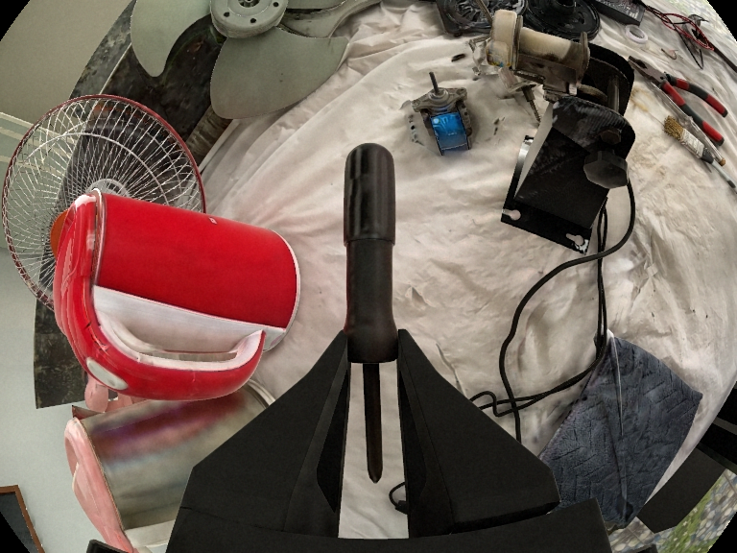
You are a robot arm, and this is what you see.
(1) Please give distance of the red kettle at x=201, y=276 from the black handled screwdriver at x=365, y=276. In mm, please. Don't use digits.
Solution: one hundred ninety-two millimetres
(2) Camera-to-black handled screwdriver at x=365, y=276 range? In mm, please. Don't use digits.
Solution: one hundred one millimetres
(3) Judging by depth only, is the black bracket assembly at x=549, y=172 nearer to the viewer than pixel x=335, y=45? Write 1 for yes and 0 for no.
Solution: 1
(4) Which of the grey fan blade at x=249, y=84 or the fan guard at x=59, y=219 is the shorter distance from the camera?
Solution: the fan guard
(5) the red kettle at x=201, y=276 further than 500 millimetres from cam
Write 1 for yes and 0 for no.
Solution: 0
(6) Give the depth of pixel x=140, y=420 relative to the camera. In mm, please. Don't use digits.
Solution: two hundred two millimetres
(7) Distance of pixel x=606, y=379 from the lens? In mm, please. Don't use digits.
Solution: one hundred ninety-eight millimetres
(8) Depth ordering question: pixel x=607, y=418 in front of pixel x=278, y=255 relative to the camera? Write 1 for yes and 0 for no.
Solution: 1
